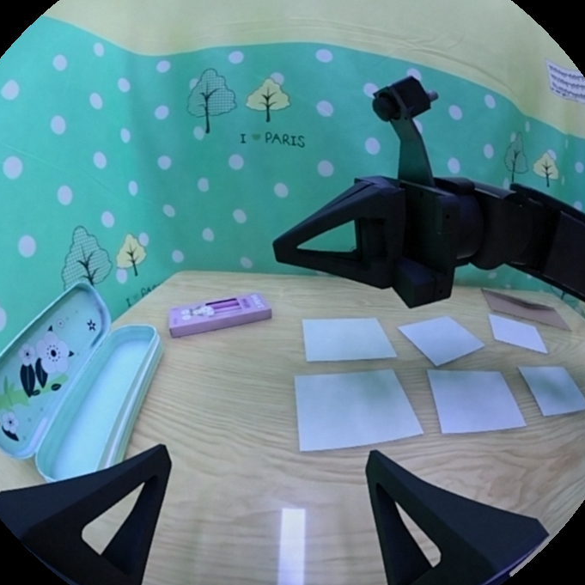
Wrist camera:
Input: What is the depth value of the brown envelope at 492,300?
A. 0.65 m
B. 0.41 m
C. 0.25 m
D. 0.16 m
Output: B.
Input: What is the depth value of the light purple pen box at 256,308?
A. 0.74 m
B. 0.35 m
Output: B.
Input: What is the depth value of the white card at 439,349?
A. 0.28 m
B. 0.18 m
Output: A.
